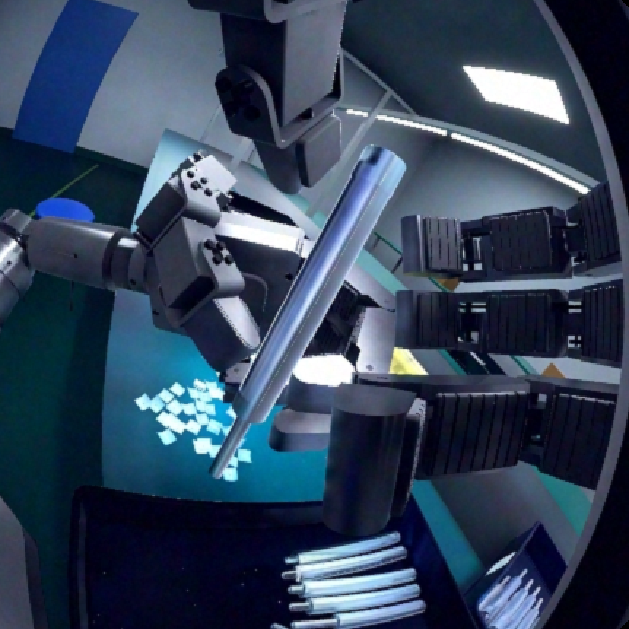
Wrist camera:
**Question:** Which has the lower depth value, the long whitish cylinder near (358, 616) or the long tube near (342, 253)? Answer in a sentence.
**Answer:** Of the long whitish cylinder near (358, 616) and the long tube near (342, 253), nearest the camera position is the long tube.

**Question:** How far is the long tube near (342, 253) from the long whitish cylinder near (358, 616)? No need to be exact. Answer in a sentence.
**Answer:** The straight-line distance between the long tube near (342, 253) and the long whitish cylinder near (358, 616) is 11 in.

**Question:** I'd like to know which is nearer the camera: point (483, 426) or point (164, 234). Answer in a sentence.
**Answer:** In this photo, of point (483, 426) and point (164, 234), the one closer to the camera is point (483, 426).

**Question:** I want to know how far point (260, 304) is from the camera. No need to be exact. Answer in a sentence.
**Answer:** In camera coordinates, point (260, 304) has a depth of 8 in.

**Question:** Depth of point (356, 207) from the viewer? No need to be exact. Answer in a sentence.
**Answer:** Point (356, 207) has a depth from the camera of 4 in.

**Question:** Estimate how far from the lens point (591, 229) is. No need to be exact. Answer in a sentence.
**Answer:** Point (591, 229) has a depth from the camera of 3 in.

